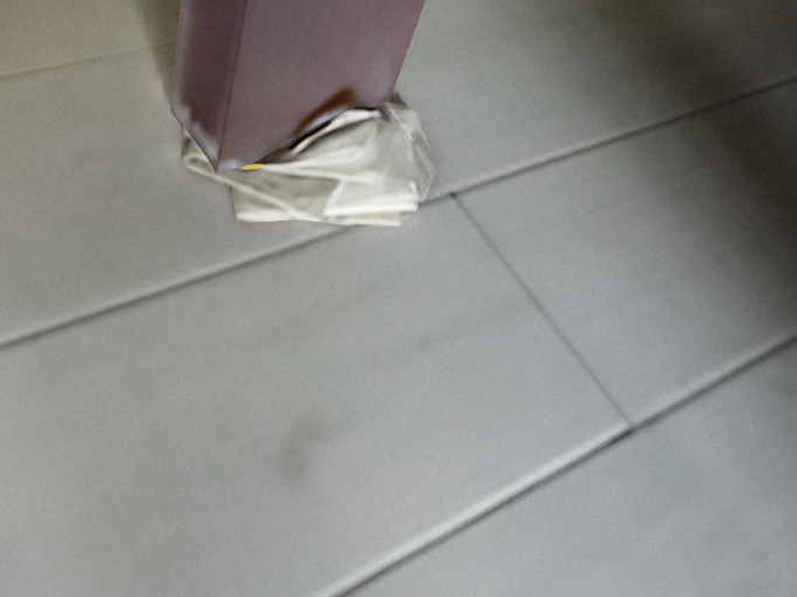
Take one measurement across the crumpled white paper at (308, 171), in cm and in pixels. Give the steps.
Actual size ≈ 12.0 cm
Endpoints: (220, 181), (434, 159)
Apparent size = √((434 - 220)² + (181 - 159)²) = 215 px
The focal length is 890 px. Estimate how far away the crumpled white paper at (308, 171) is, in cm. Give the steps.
Depth = focal length · actual size / apparent size = 890 · 12.0 / 215 = 49.7 cm
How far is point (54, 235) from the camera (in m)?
0.42
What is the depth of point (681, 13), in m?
0.67
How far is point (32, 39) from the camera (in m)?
0.49
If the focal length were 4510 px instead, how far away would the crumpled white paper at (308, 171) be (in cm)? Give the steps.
Depth = focal length · actual size / apparent size = 4510 · 12.0 / 215 = 251.7 cm
